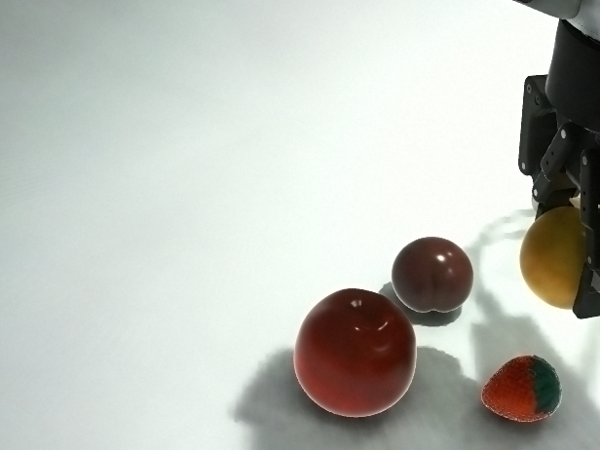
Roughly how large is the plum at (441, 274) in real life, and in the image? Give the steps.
True size ≈ 5.3 cm
Endpoints: (391, 274), (473, 274)
Apparent size = 473 − 391 = 82 px
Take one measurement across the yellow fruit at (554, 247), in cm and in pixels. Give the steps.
True size ≈ 5.5 cm
Endpoints: (540, 299), (566, 206)
Apparent size = √((566 − 540)² + (299 − 206)²) = 97 px
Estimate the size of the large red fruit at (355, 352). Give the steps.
True size ≈ 7.7 cm
Endpoints: (355, 288), (355, 416)
Apparent size = 416 − 288 = 128 px
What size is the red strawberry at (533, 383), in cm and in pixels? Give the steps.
True size ≈ 4.3 cm
Endpoints: (501, 415), (551, 366)
Apparent size = √((551 − 501)² + (415 − 366)²) = 70 px
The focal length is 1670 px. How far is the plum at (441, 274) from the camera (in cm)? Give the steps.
Distance from the camera = focal length × true size / apparent size = 1670 × 5.3 / 82 = 107.9 cm
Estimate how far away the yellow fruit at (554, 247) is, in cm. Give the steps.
Distance from the camera = focal length × true size / apparent size = 1670 × 5.5 / 97 = 94.7 cm
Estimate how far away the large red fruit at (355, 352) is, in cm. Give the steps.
Distance from the camera = focal length × true size / apparent size = 1670 × 7.7 / 128 = 100.5 cm
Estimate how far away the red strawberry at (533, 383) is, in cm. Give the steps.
Distance from the camera = focal length × true size / apparent size = 1670 × 4.3 / 70 = 102.6 cm
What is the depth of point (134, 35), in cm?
131.0
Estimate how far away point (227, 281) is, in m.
1.096
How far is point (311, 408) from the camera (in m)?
1.016
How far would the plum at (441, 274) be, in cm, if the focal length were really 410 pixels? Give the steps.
Distance from the camera = focal length × true size / apparent size = 410 × 5.3 / 82 = 26.5 cm
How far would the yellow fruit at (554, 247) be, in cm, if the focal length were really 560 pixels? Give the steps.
Distance from the camera = focal length × true size / apparent size = 560 × 5.5 / 97 = 31.8 cm
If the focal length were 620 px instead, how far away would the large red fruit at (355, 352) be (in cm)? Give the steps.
Distance from the camera = focal length × true size / apparent size = 620 × 7.7 / 128 = 37.3 cm
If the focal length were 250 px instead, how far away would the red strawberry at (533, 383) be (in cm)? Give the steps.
Distance from the camera = focal length × true size / apparent size = 250 × 4.3 / 70 = 15.4 cm
